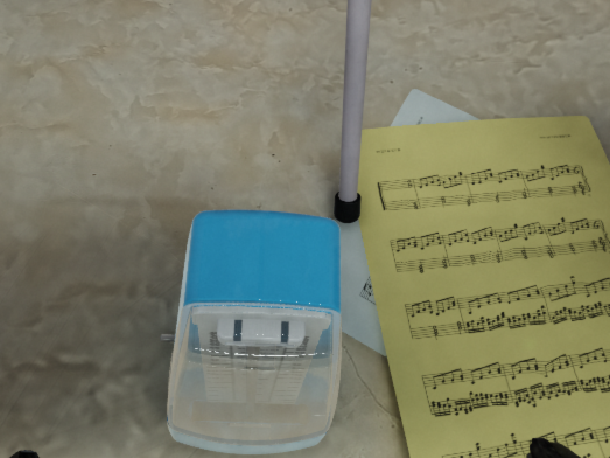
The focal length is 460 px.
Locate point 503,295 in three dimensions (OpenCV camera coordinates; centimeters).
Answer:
(13.8, 4.7, 33.2)

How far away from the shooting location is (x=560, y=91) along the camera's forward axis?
41.1 centimetres

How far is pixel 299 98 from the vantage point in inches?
14.78

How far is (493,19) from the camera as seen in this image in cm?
43.3

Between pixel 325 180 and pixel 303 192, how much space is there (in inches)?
0.78

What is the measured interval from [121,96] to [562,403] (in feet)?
1.25

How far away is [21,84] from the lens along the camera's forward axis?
349 mm

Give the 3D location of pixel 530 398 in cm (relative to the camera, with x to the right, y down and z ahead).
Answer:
(14.6, 11.1, 30.7)

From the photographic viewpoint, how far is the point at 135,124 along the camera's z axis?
34.9 centimetres

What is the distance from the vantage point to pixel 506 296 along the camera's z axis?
0.33 m

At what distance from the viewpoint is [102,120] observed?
1.136ft

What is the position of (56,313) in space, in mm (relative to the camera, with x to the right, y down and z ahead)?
(-161, 55, 291)

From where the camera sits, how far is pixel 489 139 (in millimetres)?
378

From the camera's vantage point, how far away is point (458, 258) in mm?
338

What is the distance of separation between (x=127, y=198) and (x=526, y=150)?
1.016 ft
